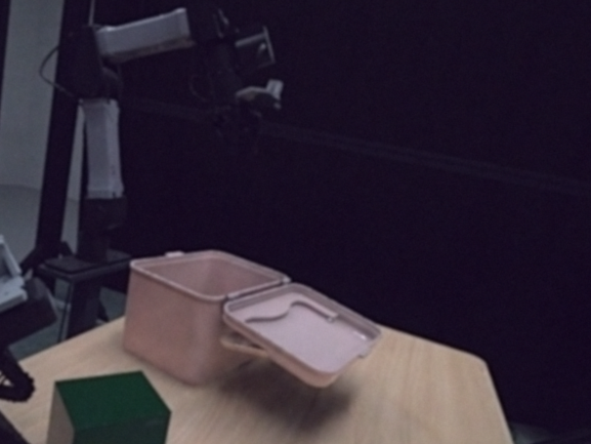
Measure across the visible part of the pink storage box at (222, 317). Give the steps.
Physical size ≈ 34.6 cm
Edges: (125, 317), (365, 319)
Size in pixels = √((365 - 125)² + (319 - 317)²) = 240 px
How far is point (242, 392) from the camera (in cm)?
59.3
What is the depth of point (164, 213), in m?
2.309
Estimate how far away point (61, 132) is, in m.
1.998
